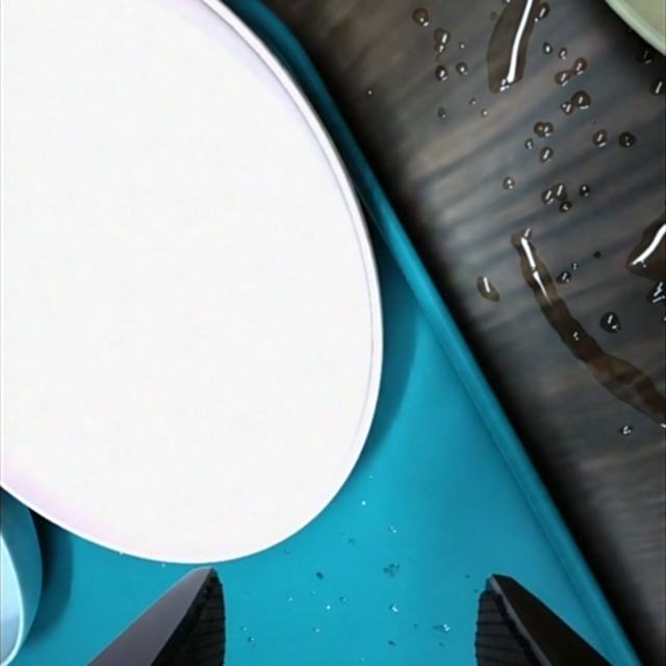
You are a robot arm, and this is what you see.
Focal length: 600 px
From the tips of the fingers, how far forward along the approach axis is the surface at <118, 562>?
A) 12.8 cm B) 7.2 cm C) 23.0 cm
Answer: A
Find the left/right offset of the surface at <526, 560> relative to the tips of the gripper.
A) left: 5.0 cm B) right: 5.0 cm
Answer: B
What forward advance puts the fingertips level with the surface at <526, 560>?
A) 1.9 cm B) 6.7 cm C) 3.6 cm D) 1.0 cm
Answer: B
